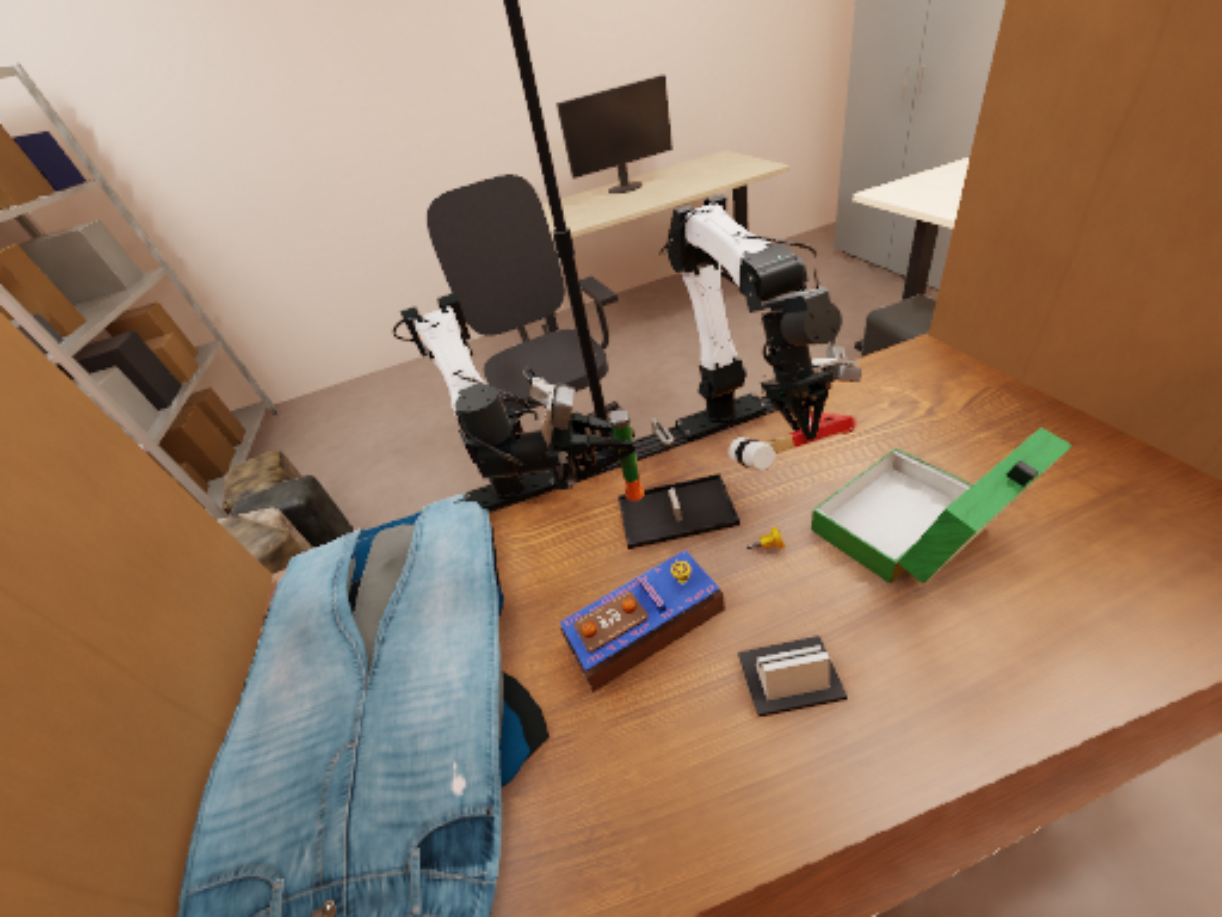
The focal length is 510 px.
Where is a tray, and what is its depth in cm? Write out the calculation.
Pixel: (705, 495)
Endpoints: (623, 522), (729, 499)
Apparent size = sqrt((729 - 623)**2 + (522 - 499)**2) = 108 px
Actual size ~ 21.0 cm
Depth = focal length * actual size / apparent size = 510 * 21.0 / 108 = 99.2 cm
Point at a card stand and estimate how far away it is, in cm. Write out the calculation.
Pixel: (807, 677)
Endpoints: (747, 685), (834, 667)
Apparent size = sqrt((834 - 747)**2 + (685 - 667)**2) = 89 px
Actual size ~ 12.3 cm
Depth = focal length * actual size / apparent size = 510 * 12.3 / 89 = 70.5 cm
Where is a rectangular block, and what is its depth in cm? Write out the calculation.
Pixel: (671, 598)
Endpoints: (572, 646), (703, 568)
Apparent size = sqrt((703 - 572)**2 + (646 - 568)**2) = 152 px
Actual size ~ 23.2 cm
Depth = focal length * actual size / apparent size = 510 * 23.2 / 152 = 77.8 cm
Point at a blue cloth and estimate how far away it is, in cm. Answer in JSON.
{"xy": [511, 734], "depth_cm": 71.9}
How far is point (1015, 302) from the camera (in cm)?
103.8
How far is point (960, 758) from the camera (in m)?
0.61
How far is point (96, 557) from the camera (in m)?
0.69
